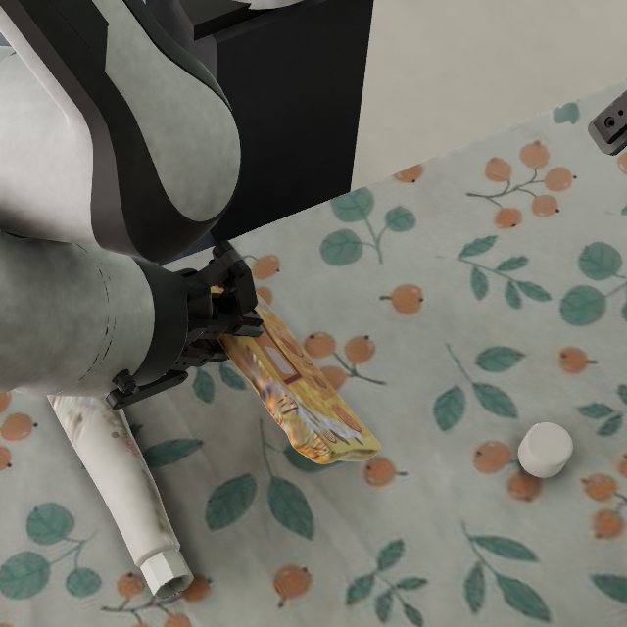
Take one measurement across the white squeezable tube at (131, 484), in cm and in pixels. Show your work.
Real size ≈ 3.5 cm
Opposite edges: (103, 499), (151, 475)
Size in pixels = sqrt((151 - 103)^2 + (499 - 475)^2) = 54 px
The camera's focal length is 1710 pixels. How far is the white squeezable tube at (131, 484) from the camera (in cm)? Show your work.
Distance = focal length * real size / size in pixels = 1710 * 3.5 / 54 = 110.8 cm
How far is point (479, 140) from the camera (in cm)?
128.6
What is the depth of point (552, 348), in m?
1.207
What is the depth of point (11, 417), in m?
1.164
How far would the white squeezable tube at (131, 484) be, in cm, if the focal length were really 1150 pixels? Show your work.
Distance = focal length * real size / size in pixels = 1150 * 3.5 / 54 = 74.5 cm
